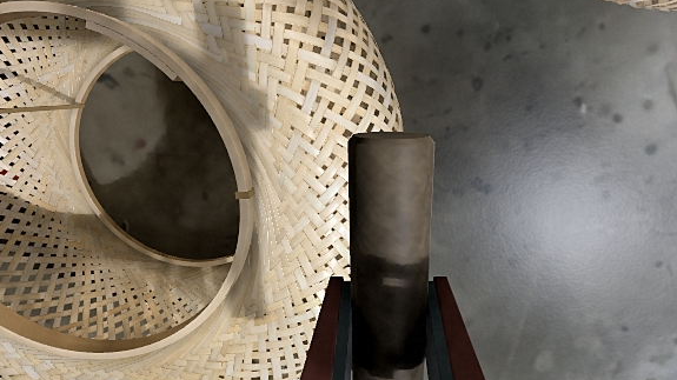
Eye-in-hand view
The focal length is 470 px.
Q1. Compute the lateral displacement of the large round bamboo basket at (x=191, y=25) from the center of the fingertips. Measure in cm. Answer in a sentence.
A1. It's 11.4 cm to the left.

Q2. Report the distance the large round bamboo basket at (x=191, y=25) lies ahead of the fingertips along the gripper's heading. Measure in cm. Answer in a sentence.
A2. I'd say 18.1 cm.

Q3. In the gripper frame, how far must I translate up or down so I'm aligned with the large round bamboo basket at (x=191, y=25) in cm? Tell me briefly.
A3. Estimate: 7.1 cm up.

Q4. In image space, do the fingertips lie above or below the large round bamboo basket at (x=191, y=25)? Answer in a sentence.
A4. The fingertips appear below the large round bamboo basket at (x=191, y=25) in the photo.

